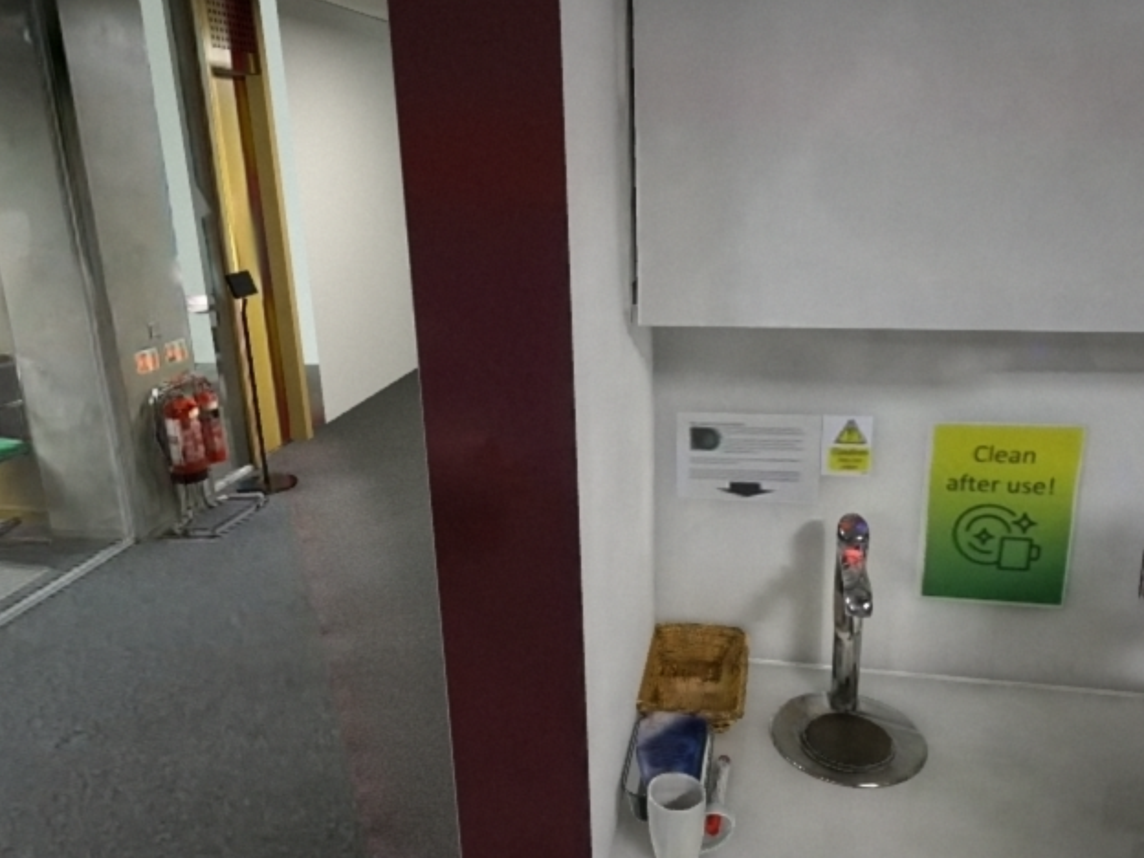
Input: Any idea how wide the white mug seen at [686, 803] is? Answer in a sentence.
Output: The width of the white mug seen at [686, 803] is 0.1 m.
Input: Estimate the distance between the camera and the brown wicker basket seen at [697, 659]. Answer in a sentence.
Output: The brown wicker basket seen at [697, 659] is at a depth of 1.5 m.
